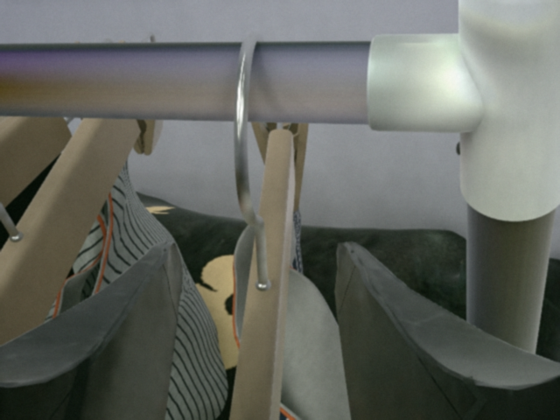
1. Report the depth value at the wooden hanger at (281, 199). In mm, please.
226
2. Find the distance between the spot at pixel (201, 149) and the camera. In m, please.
0.655
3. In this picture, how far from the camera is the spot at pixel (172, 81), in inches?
5.9
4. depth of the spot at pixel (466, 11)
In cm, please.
12.3
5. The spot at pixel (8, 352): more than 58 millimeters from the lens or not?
yes
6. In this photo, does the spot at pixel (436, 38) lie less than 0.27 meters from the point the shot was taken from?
yes
